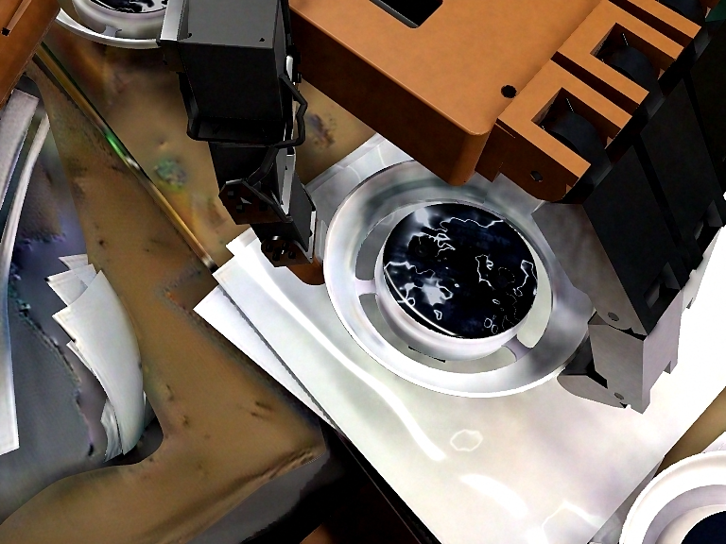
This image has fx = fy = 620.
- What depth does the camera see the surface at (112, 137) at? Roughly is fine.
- 18 inches
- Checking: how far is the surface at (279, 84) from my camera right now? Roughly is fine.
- 9 inches
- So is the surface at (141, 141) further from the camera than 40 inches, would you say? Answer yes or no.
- no
